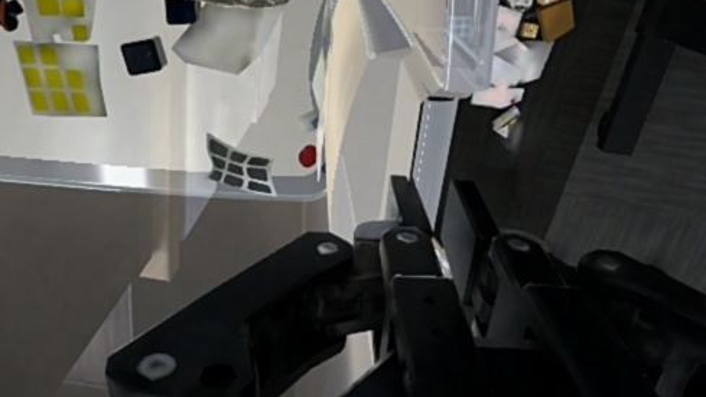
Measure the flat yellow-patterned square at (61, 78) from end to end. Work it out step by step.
Physical size ≈ 6.1 cm
Opposite edges: (23, 78), (100, 78)
Size in pixels = 100 - 23 = 77 px
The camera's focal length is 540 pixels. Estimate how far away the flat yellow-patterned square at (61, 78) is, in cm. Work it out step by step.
Distance from the camera = focal length × physical size / size in pixels = 540 × 6.1 / 77 = 42.8 cm
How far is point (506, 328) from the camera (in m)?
0.112
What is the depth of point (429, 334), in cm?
8.8
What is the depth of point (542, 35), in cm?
122.8
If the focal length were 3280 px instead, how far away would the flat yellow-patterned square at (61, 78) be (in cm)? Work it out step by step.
Distance from the camera = focal length × physical size / size in pixels = 3280 × 6.1 / 77 = 259.8 cm
